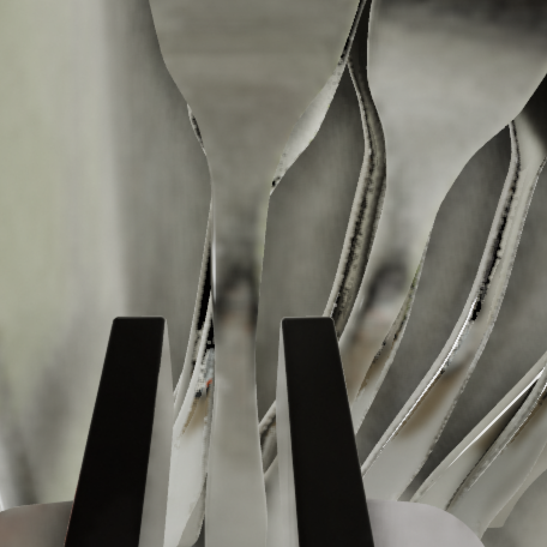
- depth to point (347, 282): 10 centimetres.
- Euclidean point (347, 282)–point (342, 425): 3 centimetres.
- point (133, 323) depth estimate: 8 centimetres.
